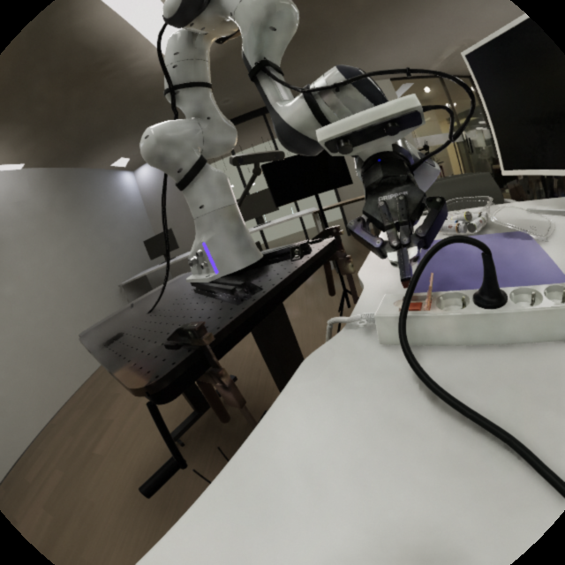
farther-by pixel [327, 178] vs the black plug near [497, 299]	123 centimeters
pixel [273, 424] depth	21 centimeters
straight-line distance pixel [269, 562] to the black plug near [497, 299]	28 centimeters
nearest pick (pixel [412, 410], pixel [269, 562])	Pixel [269, 562]
pixel [532, 318] compared to pixel [321, 328], nearer	Pixel [532, 318]
lens-to-pixel [186, 409] distance	135 centimeters
